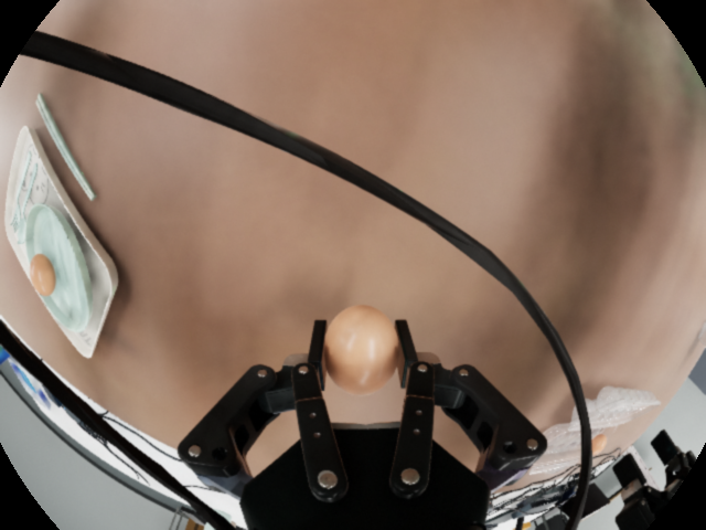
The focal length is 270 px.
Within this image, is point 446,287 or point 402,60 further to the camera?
point 446,287

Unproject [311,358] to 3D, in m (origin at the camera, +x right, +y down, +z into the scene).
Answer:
(-0.020, 0.046, 0.127)

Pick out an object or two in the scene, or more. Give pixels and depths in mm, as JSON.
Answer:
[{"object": "clear plastic egg carton", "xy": [601, 410], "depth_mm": 226}, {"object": "light green plate", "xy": [75, 285], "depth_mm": 223}, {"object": "chopsticks", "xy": [78, 170], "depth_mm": 174}, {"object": "brown egg", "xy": [374, 345], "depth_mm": 127}]

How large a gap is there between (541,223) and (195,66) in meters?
0.321

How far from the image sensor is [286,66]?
0.521 feet

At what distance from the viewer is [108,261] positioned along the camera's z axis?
20.6 centimetres

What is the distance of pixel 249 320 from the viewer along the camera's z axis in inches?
9.30

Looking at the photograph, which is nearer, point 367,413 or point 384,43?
point 384,43

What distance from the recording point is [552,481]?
45.1 centimetres

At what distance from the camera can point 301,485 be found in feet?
0.216

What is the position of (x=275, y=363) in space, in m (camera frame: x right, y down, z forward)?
(-0.078, 0.100, 0.255)

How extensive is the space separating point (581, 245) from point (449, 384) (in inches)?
8.61

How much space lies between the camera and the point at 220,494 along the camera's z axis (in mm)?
439

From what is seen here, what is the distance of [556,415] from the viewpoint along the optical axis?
0.997 ft

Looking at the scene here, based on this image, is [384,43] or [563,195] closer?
[384,43]

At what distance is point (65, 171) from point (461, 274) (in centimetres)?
44.8

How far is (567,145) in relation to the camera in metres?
0.171

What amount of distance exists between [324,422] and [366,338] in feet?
0.162
